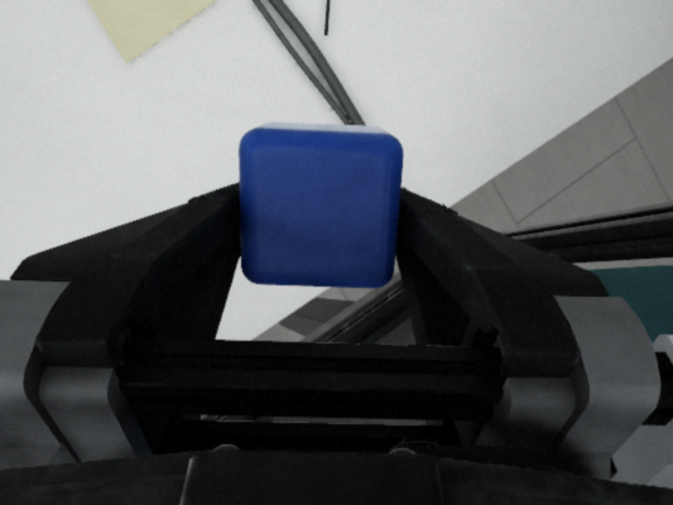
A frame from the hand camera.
Question: I'm trying to figure out if the desk cables @ (308, 46) or the blue cube @ (315, 179) is closer to the camera. Which?
Answer: blue cube

Question: Give me the range from the camera to the spot at pixel (672, 423). I need it in cm. Leave out the unit.
Answer: 8.9

Question: how far away is the spot at pixel (5, 53) from the camera in this shot
I need it in cm. Leave out the unit.
Answer: 32.6

Question: From the camera, how far is the spot at pixel (606, 202), in cm? Leave out the unit.
Answer: 137.1

Question: Quick one: depth of the spot at pixel (595, 397), in cm? Leave out the unit.
Answer: 7.6

